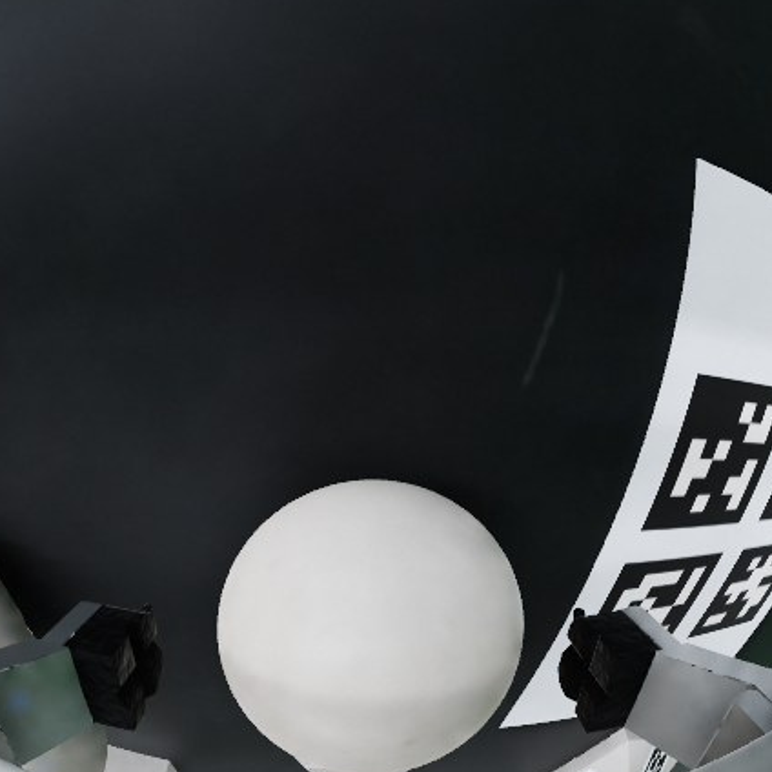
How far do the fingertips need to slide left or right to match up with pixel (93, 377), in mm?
63 millimetres left.
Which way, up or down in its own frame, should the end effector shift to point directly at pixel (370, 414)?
Up.
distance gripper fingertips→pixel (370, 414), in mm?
49 millimetres.
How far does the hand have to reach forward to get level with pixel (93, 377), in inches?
1 inch.
